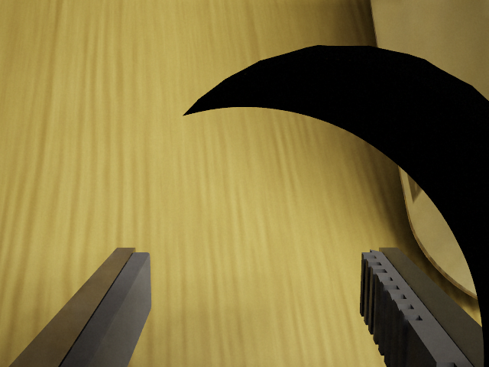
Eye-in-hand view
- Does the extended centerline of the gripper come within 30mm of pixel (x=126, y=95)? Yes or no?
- no
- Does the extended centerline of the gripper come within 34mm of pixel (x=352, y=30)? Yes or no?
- no
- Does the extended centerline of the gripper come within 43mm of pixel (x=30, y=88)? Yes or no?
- no
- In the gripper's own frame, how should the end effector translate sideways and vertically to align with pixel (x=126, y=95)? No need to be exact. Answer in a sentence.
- The sideways and vertical offset from the gripper's axis to pixel (x=126, y=95) is 0.05m left and 0.03m up.
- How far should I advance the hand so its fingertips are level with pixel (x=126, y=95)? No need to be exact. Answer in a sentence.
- The gripper's remaining advance to be level with pixel (x=126, y=95) is 0.13m.
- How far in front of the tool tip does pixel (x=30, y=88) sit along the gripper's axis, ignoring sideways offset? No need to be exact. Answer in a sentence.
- The along-axis distance from the fingertips to pixel (x=30, y=88) works out to 0.13m.
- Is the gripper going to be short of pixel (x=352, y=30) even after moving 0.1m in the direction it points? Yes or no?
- yes
